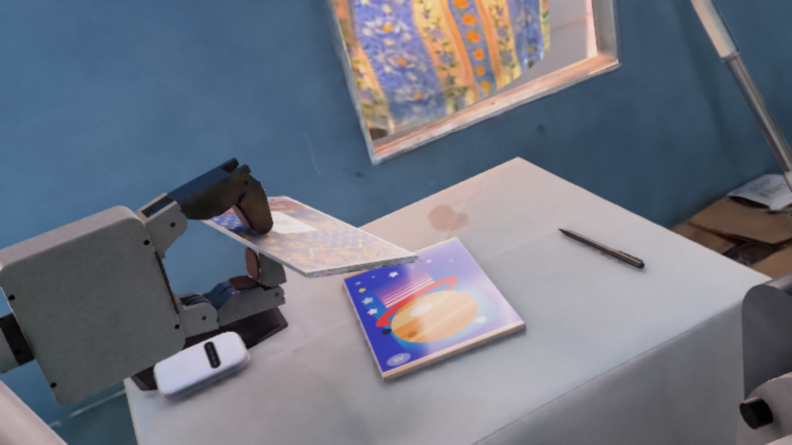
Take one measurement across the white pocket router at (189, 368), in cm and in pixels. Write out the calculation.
Physical size ≈ 10.8 cm
Edges: (156, 385), (244, 343)
Size in pixels = √((244 − 156)² + (385 − 343)²) = 98 px
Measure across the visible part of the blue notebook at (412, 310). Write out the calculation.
Physical size ≈ 16.3 cm
Edges: (363, 330), (490, 281)
Size in pixels = √((490 − 363)² + (330 − 281)²) = 136 px
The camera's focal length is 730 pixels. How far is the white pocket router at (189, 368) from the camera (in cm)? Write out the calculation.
Depth = focal length × physical size / size in pixels = 730 × 10.8 / 98 = 80.4 cm
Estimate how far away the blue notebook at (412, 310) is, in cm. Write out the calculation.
Depth = focal length × physical size / size in pixels = 730 × 16.3 / 136 = 87.5 cm
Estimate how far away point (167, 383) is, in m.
0.842
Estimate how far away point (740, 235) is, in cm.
166.7
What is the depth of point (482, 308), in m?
0.834
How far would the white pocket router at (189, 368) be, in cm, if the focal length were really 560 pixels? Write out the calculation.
Depth = focal length × physical size / size in pixels = 560 × 10.8 / 98 = 61.7 cm
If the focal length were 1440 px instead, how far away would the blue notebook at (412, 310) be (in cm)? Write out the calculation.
Depth = focal length × physical size / size in pixels = 1440 × 16.3 / 136 = 172.6 cm
